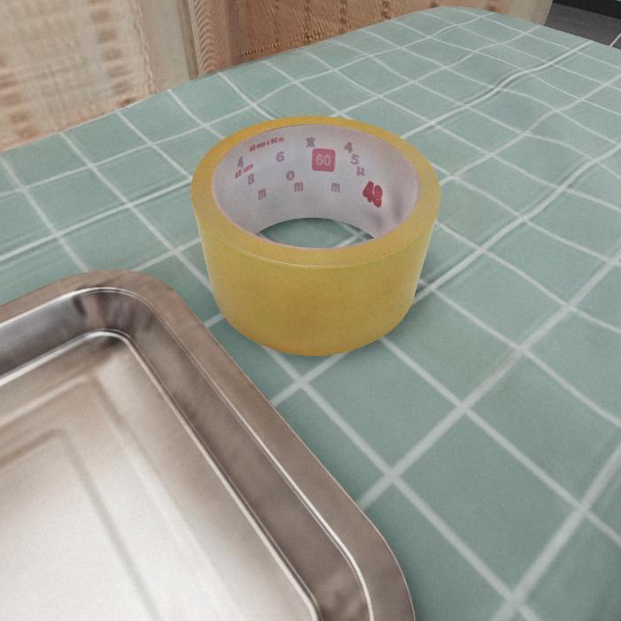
**Give the depth of the yellow tape roll at (x=333, y=314) relative to the camera.**
170 mm

**Checking: how far is the spot at (x=529, y=406) from my camera right now?**
176 mm

**the depth at the spot at (x=60, y=437)?**
163 mm

**In three-dimensional space, how far apart are the spot at (x=208, y=455) and the yellow tape roll at (x=333, y=314)?**
65 mm

**how far away is the spot at (x=111, y=292) from the camera in this shot**
186 mm

**If I'm looking through this camera, how far away is the spot at (x=208, y=455)?**
160 mm

